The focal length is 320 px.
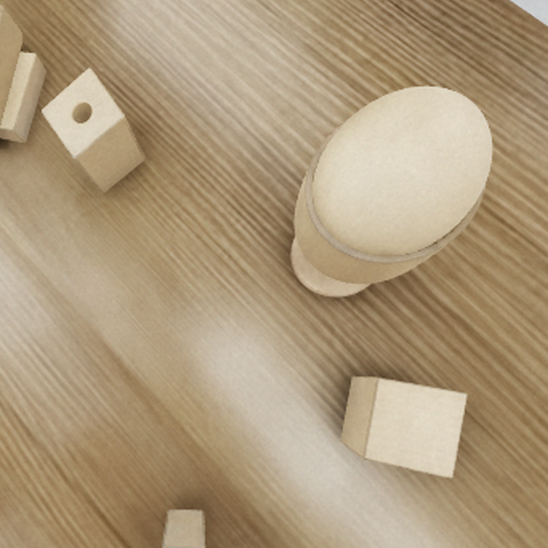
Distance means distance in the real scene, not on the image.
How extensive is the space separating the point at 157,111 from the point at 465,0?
0.142 m

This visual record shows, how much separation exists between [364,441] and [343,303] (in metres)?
0.063

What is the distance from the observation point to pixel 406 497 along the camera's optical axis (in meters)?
0.140

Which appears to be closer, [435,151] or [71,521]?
[435,151]

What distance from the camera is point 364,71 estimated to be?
0.647 ft

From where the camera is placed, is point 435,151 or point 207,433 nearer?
point 435,151

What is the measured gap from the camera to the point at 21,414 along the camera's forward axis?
0.427ft

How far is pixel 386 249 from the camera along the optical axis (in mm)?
106

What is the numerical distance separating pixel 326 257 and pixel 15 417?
172 mm

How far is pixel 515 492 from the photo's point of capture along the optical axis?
0.145 metres

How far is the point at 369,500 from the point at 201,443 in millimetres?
78

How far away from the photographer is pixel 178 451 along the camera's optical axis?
134 millimetres

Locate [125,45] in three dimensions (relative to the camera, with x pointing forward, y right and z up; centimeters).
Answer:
(19.6, -8.6, 11.6)

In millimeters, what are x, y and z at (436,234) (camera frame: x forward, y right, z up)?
(105, 38, 6)

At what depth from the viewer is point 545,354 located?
0.537 ft

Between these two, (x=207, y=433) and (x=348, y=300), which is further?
(x=348, y=300)

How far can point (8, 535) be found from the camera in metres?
0.109
